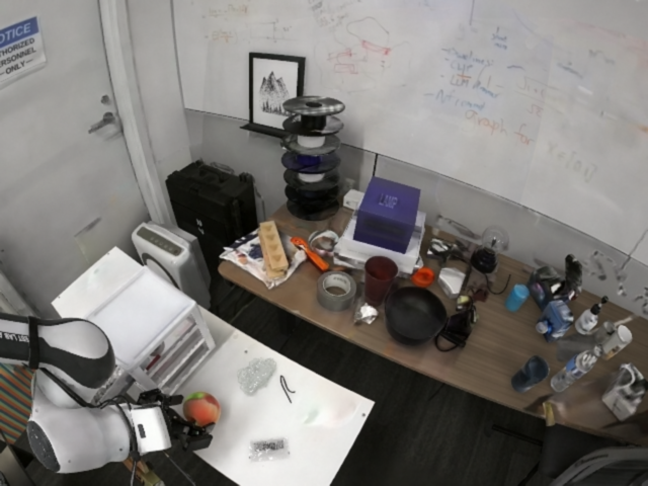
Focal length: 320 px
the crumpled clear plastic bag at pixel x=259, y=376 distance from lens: 63.1 centimetres.
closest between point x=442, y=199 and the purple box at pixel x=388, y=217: The purple box at pixel x=388, y=217.
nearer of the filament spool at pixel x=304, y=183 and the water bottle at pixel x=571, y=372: The water bottle.
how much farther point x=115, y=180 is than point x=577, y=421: 85.2 centimetres.
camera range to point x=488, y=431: 117.0 centimetres.
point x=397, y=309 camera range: 89.1 centimetres.
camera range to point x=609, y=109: 64.0 centimetres.
